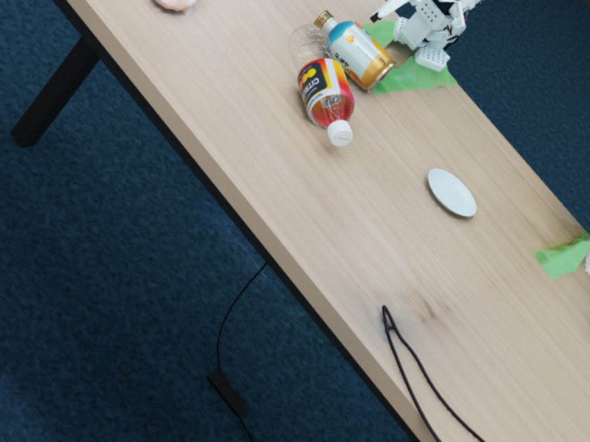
From the camera, how far is the point at x=481, y=311? About 2.05 meters
Depth of the plastic bottle at pixel x=310, y=60 from the viewer? About 2.12 meters
Say the depth of the small white saucer plate at pixel x=458, y=199. About 2.21 meters
Quick one: the point at x=79, y=22 or the point at x=365, y=434, which is farther out from the camera? The point at x=365, y=434
